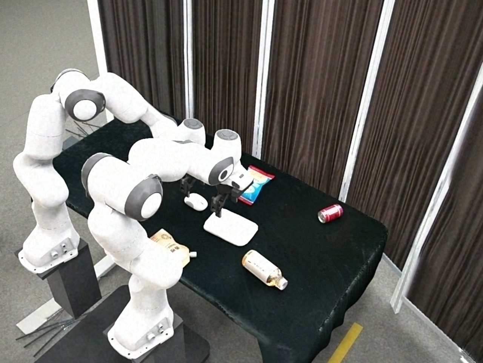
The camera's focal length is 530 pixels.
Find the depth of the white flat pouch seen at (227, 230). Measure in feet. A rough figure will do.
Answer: ~7 ft
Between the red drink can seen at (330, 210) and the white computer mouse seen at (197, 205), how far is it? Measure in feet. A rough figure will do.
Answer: ~2 ft
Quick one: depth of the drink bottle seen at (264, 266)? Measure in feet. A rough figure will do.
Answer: ~6 ft
